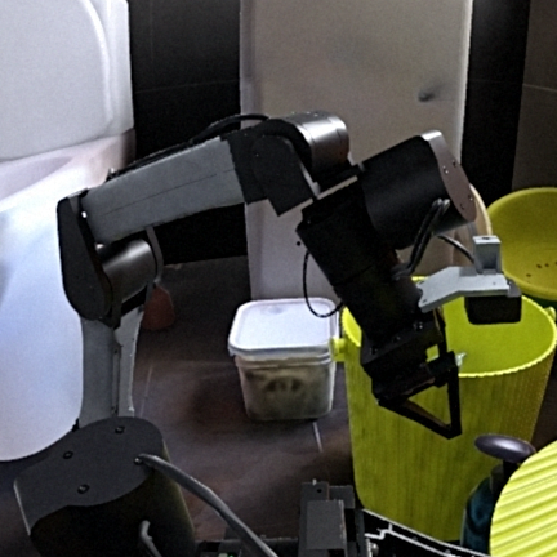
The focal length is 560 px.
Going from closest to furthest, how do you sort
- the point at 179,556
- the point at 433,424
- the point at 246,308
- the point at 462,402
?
the point at 179,556, the point at 433,424, the point at 462,402, the point at 246,308

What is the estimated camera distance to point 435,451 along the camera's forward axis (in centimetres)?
55.8

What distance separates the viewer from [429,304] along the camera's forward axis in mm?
403

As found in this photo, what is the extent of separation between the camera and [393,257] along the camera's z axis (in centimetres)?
41.1

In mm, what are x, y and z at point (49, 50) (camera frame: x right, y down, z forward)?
(-543, -535, 1160)

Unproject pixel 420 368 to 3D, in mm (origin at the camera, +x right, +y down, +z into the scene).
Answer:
(103, 64, 388)

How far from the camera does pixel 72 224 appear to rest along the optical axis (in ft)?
1.65

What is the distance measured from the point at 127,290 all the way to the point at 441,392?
0.33 meters

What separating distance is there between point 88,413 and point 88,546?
473mm

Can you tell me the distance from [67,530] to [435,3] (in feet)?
3.04

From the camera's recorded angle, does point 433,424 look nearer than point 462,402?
Yes

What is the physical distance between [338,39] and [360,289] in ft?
2.03

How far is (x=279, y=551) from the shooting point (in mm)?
246

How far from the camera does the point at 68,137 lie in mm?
1240

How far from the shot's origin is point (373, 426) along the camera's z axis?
60.3cm

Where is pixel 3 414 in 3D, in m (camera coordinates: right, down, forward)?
(-0.474, 0.195, 0.849)

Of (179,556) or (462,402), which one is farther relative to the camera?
(462,402)

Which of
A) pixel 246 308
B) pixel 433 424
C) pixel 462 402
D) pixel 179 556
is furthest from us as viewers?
pixel 246 308

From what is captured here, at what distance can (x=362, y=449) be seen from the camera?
2.102 ft

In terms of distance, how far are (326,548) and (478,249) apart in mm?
283

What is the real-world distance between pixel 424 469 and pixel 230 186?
1.242 feet

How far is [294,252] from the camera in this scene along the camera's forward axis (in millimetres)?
1003
